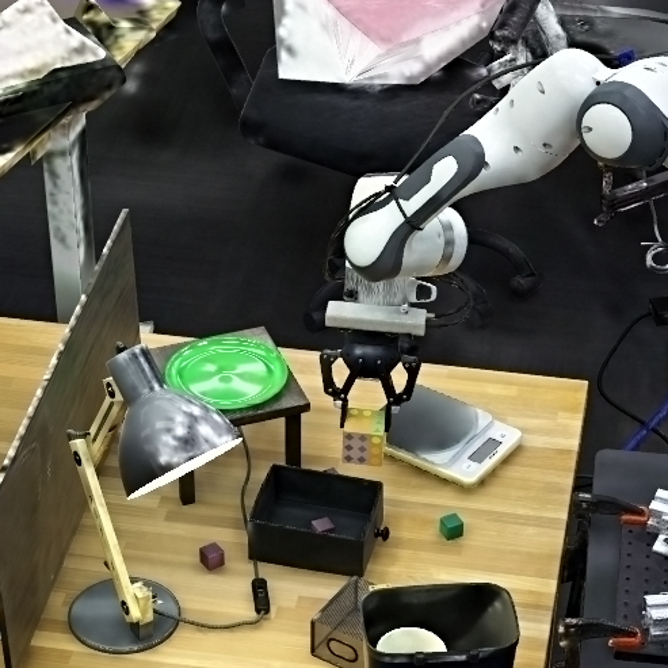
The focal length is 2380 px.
Quick one: depth of the dark wooden board at (35, 491)?
Answer: Roughly 3.11 meters
Please tell me the depth of the green plate at (231, 380) as seen from the camera.
Answer: Roughly 3.37 meters
Range to the black open box at (358, 507)?
Answer: Roughly 3.36 meters
depth of the surface at (470, 401)
Answer: Roughly 3.60 meters
Looking at this photo, what's the depth of the digital scale at (436, 449)?
Answer: Roughly 3.45 meters
Along the viewing direction, how far away is the desk lamp at (145, 461)?
Answer: Roughly 2.77 meters
